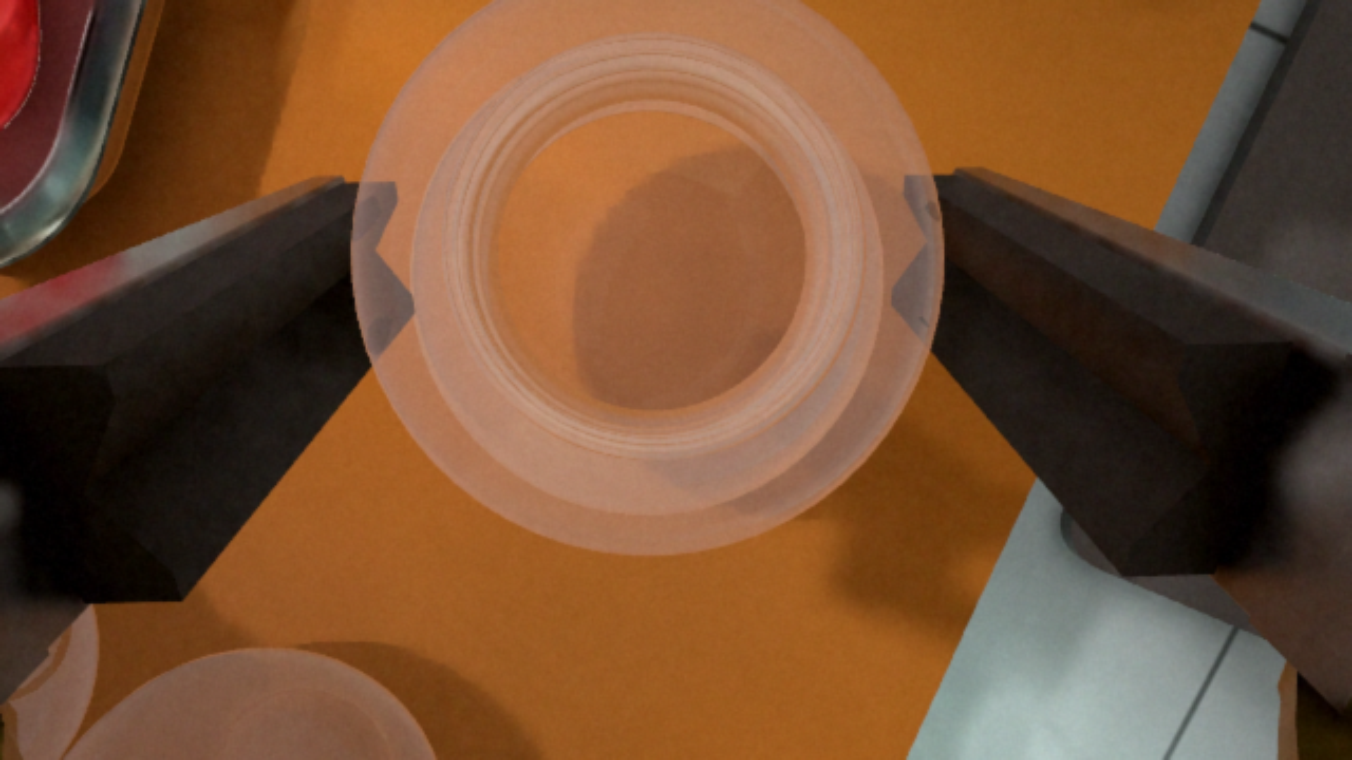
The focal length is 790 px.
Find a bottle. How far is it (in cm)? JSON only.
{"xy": [562, 340], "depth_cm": 20.9}
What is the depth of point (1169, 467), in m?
0.062
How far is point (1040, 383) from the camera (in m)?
0.081
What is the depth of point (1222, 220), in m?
0.500
